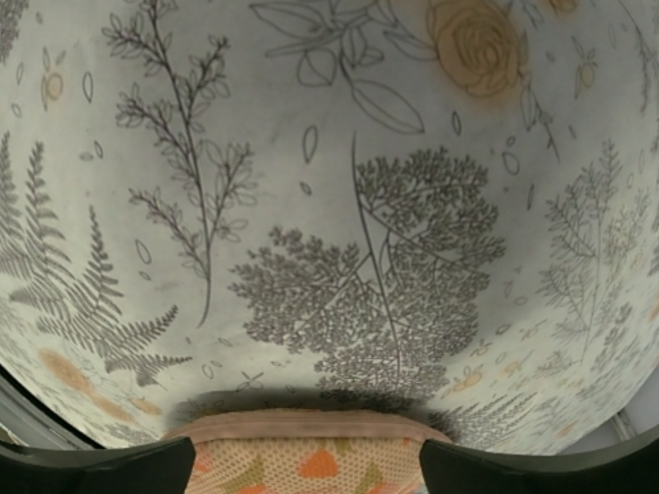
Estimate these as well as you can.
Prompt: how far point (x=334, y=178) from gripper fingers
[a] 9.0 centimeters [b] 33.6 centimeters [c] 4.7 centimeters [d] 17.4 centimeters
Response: a

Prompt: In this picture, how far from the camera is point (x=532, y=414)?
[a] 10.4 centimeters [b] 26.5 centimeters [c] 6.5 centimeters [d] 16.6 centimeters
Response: d

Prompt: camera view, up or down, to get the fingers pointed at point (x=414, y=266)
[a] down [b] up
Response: b

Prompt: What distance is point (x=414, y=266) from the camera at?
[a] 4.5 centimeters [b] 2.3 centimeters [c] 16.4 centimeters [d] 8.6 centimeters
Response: d

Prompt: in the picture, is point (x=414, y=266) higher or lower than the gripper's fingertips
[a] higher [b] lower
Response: a

